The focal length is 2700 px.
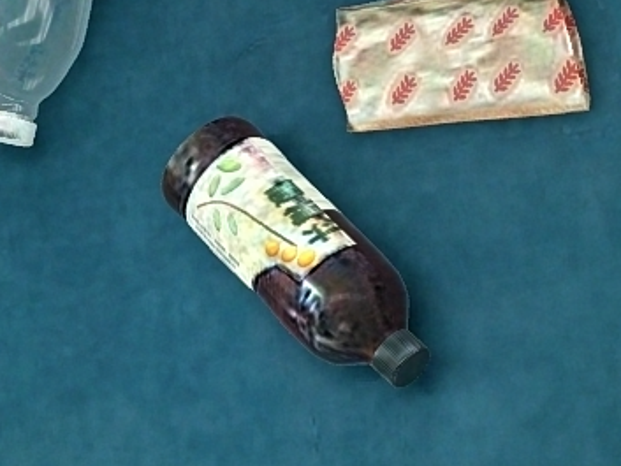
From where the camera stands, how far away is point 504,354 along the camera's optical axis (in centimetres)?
149.5

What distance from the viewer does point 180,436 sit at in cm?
158.6

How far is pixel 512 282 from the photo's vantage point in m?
1.50

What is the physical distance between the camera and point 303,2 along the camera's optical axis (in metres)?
1.59

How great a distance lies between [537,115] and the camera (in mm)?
1507

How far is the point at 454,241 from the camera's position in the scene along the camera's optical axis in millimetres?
1521

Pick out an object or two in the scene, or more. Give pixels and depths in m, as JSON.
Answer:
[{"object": "beige food package", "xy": [523, 32], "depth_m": 1.502}, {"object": "dark brown bottle", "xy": [294, 241], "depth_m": 1.496}, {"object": "clear water bottle", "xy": [25, 43], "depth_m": 1.617}]

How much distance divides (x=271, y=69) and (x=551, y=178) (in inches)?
7.76

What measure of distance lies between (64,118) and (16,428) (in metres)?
0.19

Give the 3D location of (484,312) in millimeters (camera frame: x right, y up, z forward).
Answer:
(97, -44, 1505)

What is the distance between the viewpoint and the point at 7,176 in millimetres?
1677

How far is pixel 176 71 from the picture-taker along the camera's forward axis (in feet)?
5.35

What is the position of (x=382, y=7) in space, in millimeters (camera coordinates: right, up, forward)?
(41, 129, 1551)

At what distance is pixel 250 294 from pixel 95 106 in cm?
16.6
